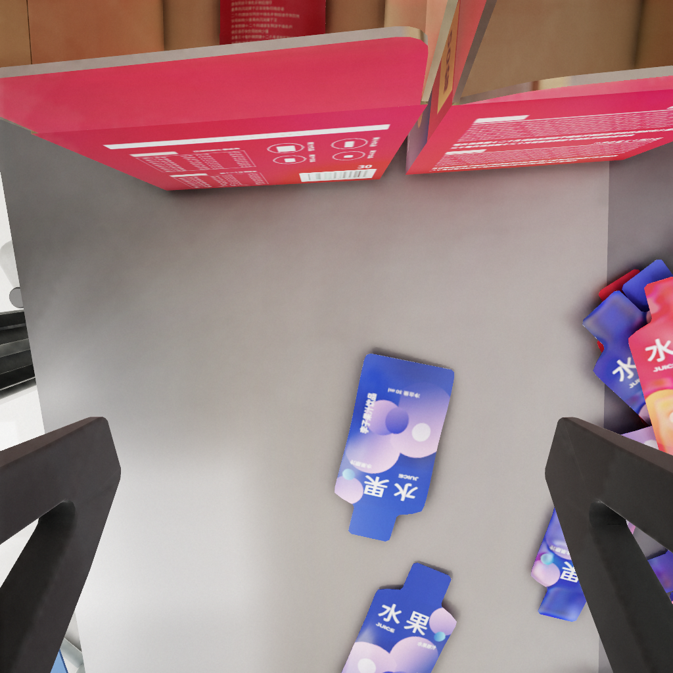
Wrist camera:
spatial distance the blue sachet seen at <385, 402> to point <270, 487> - 107 millimetres
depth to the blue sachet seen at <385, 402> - 316 millimetres
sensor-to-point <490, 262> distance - 313 millimetres
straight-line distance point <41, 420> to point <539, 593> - 1153 millimetres
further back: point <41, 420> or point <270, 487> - point <41, 420>
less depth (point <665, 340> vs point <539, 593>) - point <665, 340>
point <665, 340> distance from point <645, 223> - 82 millimetres
